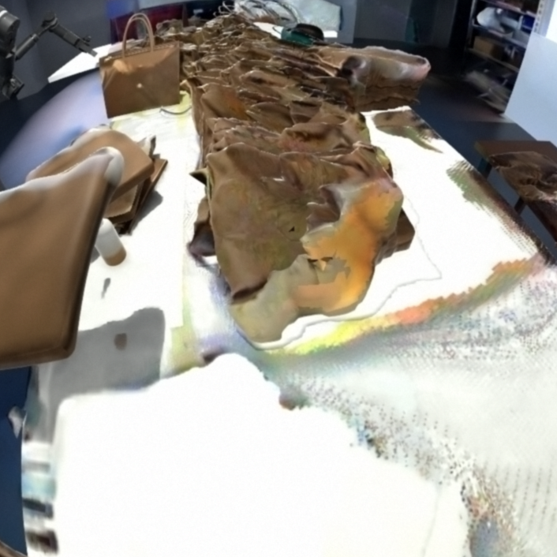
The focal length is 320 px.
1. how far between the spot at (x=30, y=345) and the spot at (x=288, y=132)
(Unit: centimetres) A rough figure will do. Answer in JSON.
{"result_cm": 67}
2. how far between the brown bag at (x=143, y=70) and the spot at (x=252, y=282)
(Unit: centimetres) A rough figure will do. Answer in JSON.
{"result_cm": 110}
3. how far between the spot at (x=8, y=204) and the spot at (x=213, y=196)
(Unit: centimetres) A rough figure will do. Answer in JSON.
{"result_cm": 38}
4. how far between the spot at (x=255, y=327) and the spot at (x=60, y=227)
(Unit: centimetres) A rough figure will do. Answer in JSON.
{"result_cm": 33}
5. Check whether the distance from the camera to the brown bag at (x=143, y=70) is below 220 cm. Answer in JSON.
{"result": true}
